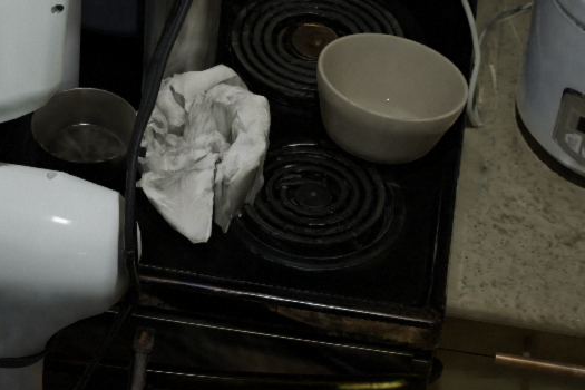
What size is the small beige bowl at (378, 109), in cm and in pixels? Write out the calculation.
Physical span ≈ 15.0 cm
Edge pixels: (319, 98), (468, 98)
Span in the image = 468 - 319 = 149 px
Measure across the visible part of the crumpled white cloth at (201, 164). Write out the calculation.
Physical span ≈ 18.6 cm
Edge pixels: (191, 241), (215, 65)
Span in the image = √((215 - 191)² + (241 - 65)²) = 178 px
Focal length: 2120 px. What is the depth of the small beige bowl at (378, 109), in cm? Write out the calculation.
Depth = focal length · physical span / span in the image = 2120 · 15.0 / 149 = 213.4 cm
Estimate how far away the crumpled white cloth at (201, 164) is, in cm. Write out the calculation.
Depth = focal length · physical span / span in the image = 2120 · 18.6 / 178 = 221.5 cm
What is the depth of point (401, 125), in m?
2.091
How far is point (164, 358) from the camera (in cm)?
211.5
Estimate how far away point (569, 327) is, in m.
2.112
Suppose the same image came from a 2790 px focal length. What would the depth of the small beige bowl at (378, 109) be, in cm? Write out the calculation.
Depth = focal length · physical span / span in the image = 2790 · 15.0 / 149 = 280.9 cm
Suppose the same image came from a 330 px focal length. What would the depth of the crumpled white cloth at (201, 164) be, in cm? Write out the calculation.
Depth = focal length · physical span / span in the image = 330 · 18.6 / 178 = 34.5 cm
